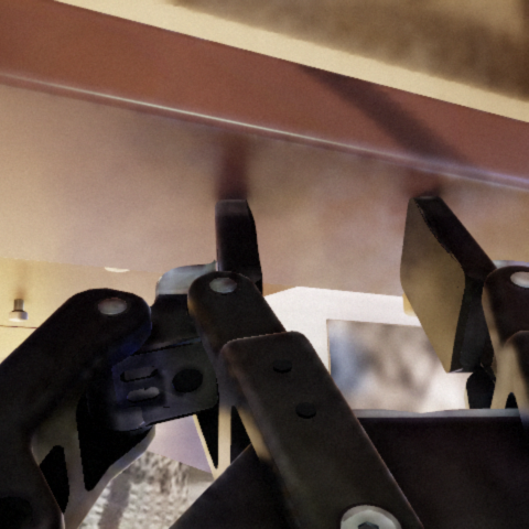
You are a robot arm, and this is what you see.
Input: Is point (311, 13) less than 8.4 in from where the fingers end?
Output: yes
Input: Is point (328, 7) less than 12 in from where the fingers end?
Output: yes
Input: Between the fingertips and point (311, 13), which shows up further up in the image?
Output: point (311, 13)
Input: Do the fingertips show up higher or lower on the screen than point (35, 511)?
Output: higher
